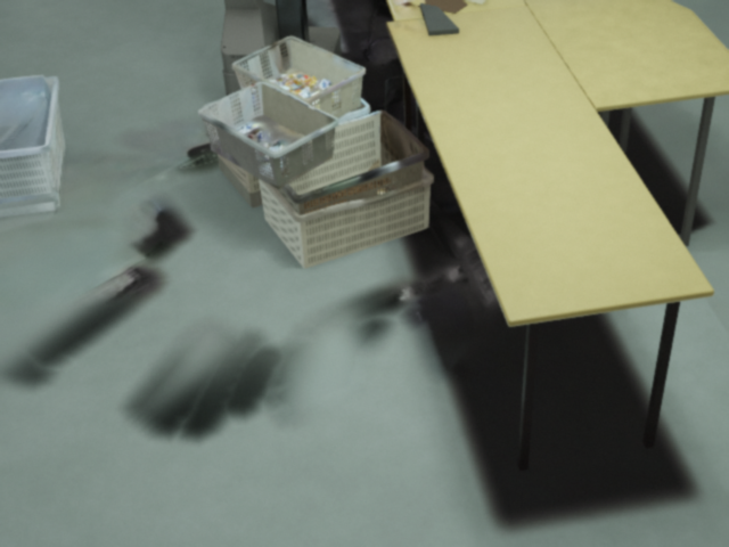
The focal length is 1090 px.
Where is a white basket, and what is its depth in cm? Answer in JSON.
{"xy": [301, 117], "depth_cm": 436.5}
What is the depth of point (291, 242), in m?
4.34
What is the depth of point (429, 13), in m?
4.31
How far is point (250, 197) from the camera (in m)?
4.61
